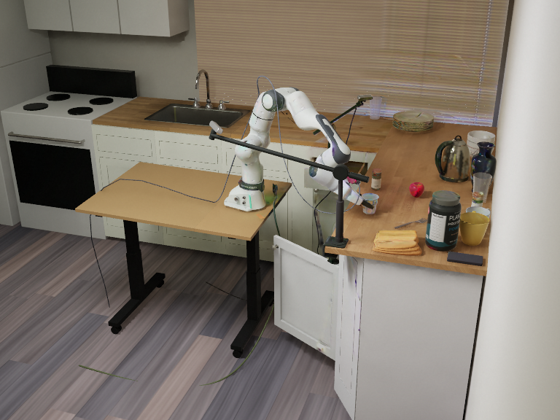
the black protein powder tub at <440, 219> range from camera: 2.71 m
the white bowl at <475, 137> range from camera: 3.82 m
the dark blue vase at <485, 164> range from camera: 3.23 m
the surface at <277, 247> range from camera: 3.47 m
